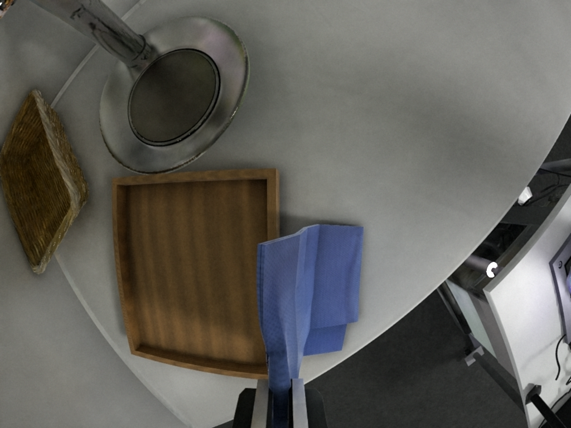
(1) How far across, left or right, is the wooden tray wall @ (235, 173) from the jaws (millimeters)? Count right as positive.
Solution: -44
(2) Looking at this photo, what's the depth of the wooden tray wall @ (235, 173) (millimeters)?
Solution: 236
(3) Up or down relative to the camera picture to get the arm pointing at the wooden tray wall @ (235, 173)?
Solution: up
